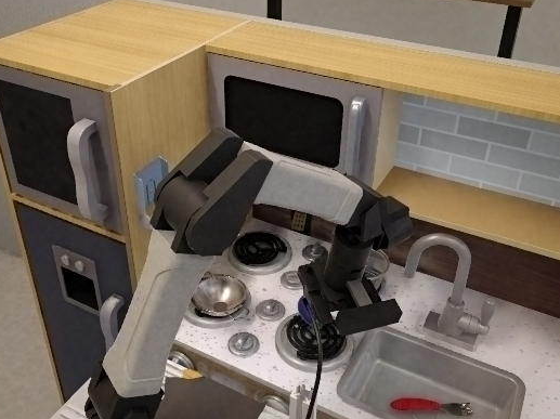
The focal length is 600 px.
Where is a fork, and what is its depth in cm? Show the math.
Position in the image: (427, 404)
Edge pixels: (392, 402), (465, 409)
Apparent span = √((465 − 392)² + (409 − 402)²) = 73 px
Real span ≈ 12.3 cm
Depth = focal length × real span ÷ apparent span = 600 × 12.3 ÷ 73 = 101.1 cm
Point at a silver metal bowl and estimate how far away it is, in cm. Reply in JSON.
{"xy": [223, 292], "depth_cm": 110.3}
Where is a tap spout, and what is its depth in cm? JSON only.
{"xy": [413, 266], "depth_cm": 99.1}
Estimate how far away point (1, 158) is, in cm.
108.0
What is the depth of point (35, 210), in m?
1.10
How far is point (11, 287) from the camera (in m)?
2.04
